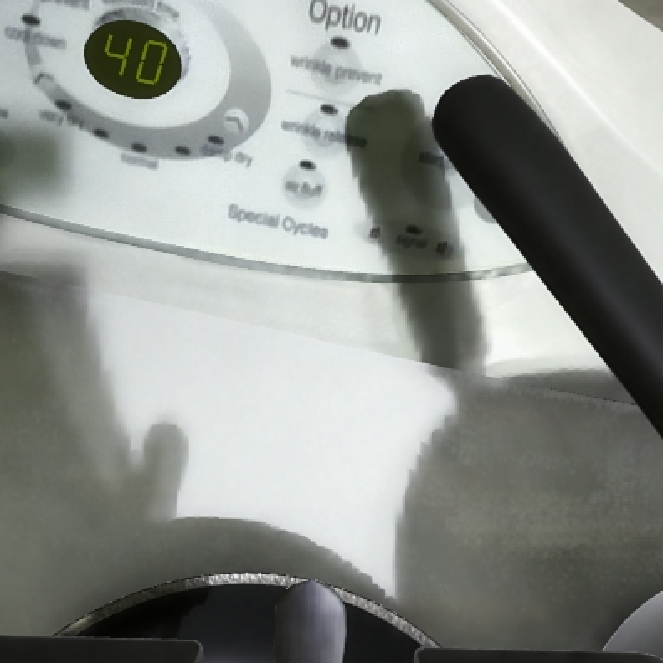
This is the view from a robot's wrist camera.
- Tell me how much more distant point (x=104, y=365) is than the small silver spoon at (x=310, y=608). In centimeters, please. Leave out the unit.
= 13.2
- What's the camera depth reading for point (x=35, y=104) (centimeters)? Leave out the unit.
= 25.6
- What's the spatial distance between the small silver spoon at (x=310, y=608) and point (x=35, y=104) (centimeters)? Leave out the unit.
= 21.2
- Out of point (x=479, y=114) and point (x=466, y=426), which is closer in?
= point (x=479, y=114)
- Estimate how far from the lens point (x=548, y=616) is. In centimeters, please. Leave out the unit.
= 25.7
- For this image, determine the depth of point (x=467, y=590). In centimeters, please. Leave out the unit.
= 25.8
